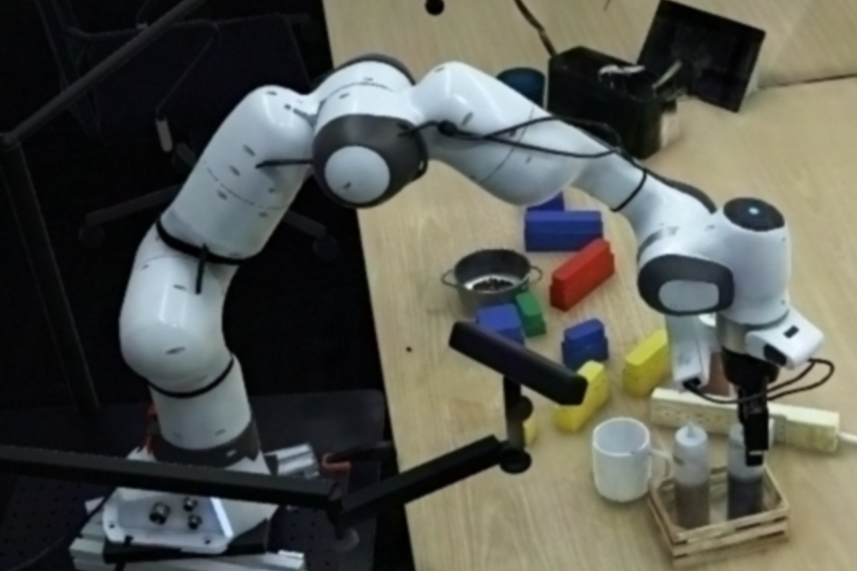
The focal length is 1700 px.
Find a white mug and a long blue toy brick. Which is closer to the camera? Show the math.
White mug: at (626, 467), depth ≈ 223.7 cm
Long blue toy brick: at (550, 227), depth ≈ 272.0 cm
Comparison: 223.7 < 272.0
Closer to the camera: white mug
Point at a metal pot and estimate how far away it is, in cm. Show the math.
Location: (478, 271)
Edge pixels: (463, 306), (517, 251)
Span in the image = sqrt((517 - 463)^2 + (306 - 251)^2) = 77 px
Physical span ≈ 12.6 cm
Distance from the camera = focal length * physical span / span in the image = 1700 * 12.6 / 77 = 278.2 cm
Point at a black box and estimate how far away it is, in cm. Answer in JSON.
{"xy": [608, 90], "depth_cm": 293.4}
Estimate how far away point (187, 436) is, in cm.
207.0
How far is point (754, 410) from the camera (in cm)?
204.2
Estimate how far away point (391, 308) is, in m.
2.648
